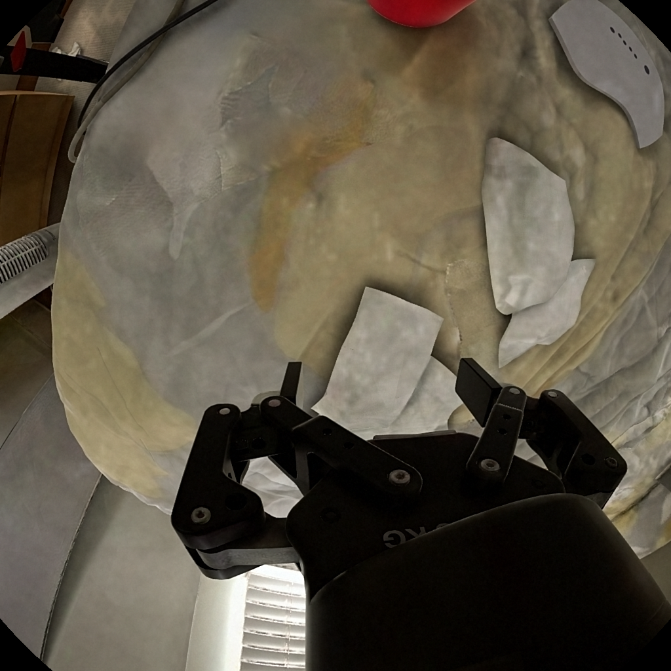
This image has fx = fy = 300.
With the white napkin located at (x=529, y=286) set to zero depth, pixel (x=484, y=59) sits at -73 mm.
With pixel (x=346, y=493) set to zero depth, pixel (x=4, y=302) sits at 258 mm.
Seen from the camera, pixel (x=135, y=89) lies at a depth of 132 mm.
